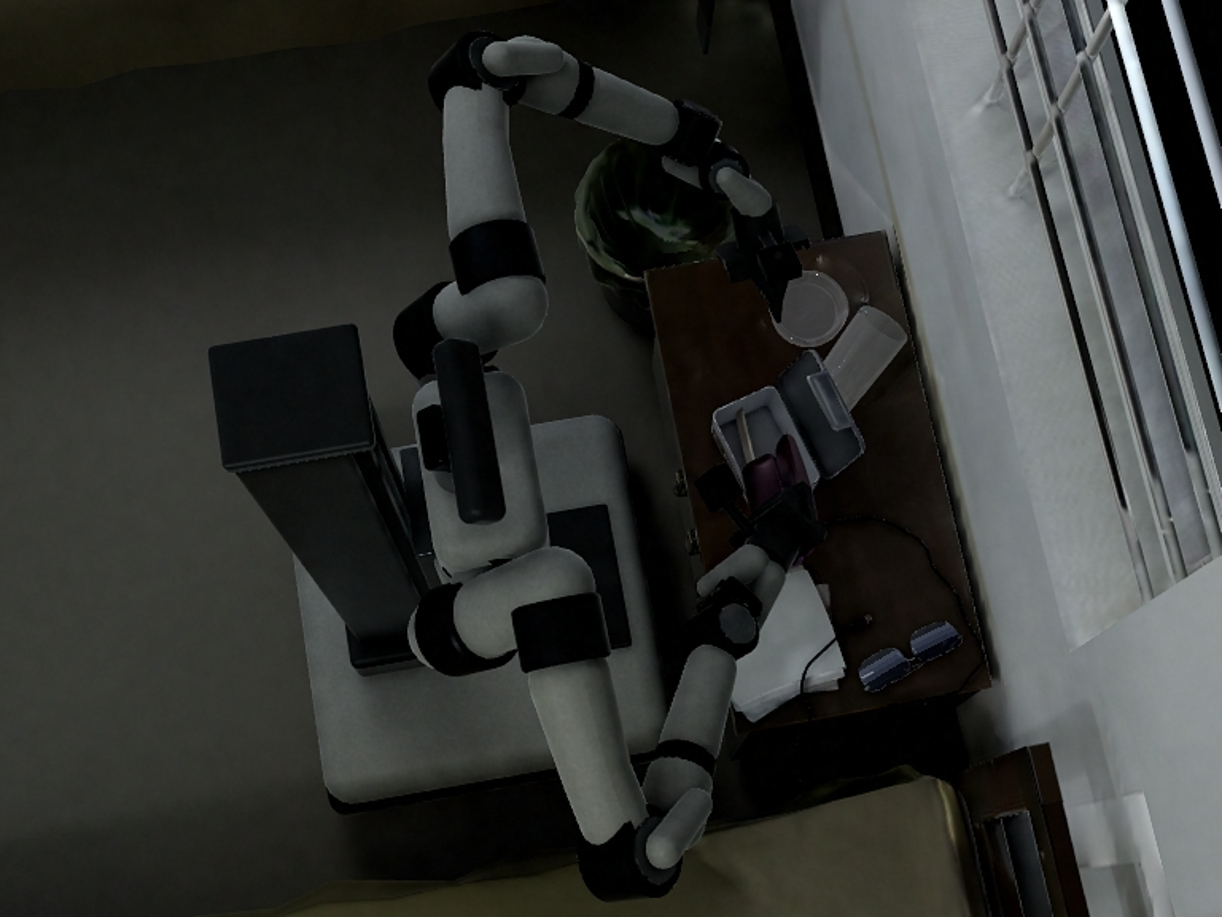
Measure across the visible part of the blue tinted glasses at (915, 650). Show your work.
Actual span ~ 12.9 cm
Endpoints: (862, 680), (954, 630)
Apparent span = sqrt((954 - 862)**2 + (680 - 630)**2) = 105 px
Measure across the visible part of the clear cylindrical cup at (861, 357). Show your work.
Actual span ~ 6.7 cm
Endpoints: (839, 339), (881, 373)
Apparent span = sqrt((881 - 839)**2 + (373 - 339)**2) = 54 px
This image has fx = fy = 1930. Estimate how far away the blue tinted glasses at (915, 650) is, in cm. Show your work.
Depth = focal length * actual span / apparent span = 1930 * 12.9 / 105 = 237.1 cm
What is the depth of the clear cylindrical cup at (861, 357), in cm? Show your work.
Depth = focal length * actual span / apparent span = 1930 * 6.7 / 54 = 239.5 cm
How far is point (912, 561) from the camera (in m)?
2.38
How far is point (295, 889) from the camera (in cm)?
270.3
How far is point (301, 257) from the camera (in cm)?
293.9
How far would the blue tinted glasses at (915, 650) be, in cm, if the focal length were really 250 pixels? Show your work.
Depth = focal length * actual span / apparent span = 250 * 12.9 / 105 = 30.7 cm
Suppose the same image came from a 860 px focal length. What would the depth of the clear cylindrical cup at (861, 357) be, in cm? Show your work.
Depth = focal length * actual span / apparent span = 860 * 6.7 / 54 = 106.7 cm
